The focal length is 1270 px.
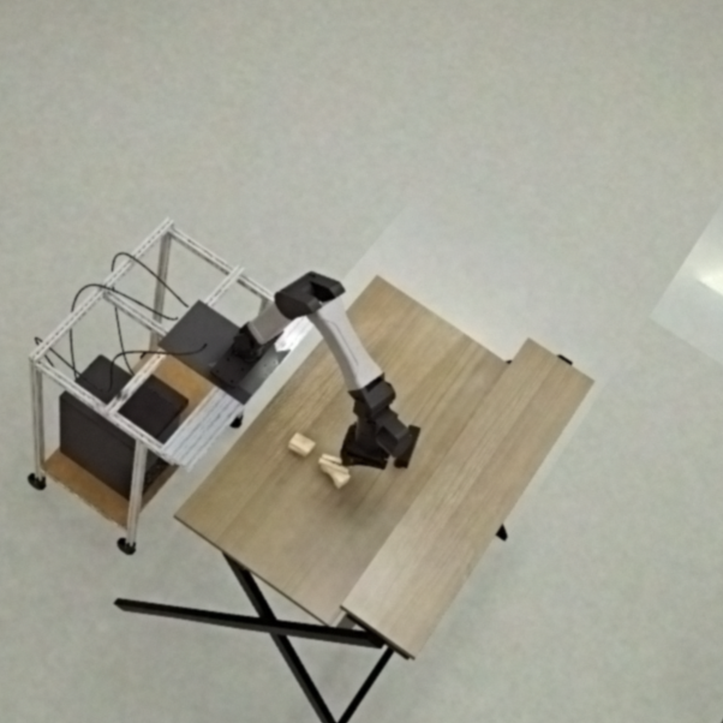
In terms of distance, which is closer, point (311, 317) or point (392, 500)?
point (311, 317)

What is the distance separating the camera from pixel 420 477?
282.9cm

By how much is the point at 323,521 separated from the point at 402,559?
229mm

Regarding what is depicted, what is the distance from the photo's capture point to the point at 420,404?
115.08 inches

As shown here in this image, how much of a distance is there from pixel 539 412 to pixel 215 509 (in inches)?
29.41

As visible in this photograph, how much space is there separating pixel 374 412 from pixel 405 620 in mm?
417

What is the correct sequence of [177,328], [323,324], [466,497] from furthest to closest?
[177,328] → [466,497] → [323,324]

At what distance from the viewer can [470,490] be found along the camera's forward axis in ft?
8.83

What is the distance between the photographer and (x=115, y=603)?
10.741ft

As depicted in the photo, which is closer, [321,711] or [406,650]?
[406,650]

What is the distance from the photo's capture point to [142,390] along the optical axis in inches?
121.04

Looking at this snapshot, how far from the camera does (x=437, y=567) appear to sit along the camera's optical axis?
2588 mm

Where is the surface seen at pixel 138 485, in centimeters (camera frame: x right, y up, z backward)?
(-52.2, -29.1, -296.2)

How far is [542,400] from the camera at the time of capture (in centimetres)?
284.0

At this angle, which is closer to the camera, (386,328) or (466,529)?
(466,529)

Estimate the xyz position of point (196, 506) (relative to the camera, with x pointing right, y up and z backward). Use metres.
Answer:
(-0.351, -0.307, -2.688)

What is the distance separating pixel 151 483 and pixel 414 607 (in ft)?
3.20

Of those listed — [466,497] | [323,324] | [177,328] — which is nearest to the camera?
[323,324]

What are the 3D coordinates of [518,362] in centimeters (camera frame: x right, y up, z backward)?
(35.6, -0.1, -287.9)

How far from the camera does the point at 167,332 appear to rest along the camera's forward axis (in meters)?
2.91

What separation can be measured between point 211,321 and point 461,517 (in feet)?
2.43

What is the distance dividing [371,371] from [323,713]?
97.6 centimetres

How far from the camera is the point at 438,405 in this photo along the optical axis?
293.1 centimetres
